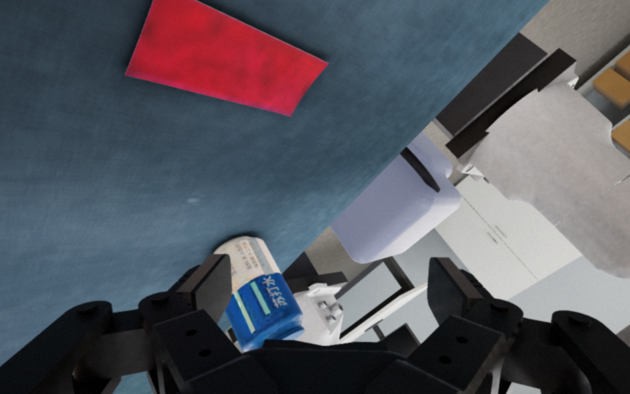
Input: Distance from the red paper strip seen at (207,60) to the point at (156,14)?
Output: About 3.3 centimetres.
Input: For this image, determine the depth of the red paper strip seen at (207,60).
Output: About 17.6 centimetres.
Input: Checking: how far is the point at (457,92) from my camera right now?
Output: About 35.8 centimetres.
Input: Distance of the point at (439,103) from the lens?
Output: About 35.7 centimetres.
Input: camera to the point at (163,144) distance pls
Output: About 20.8 centimetres.
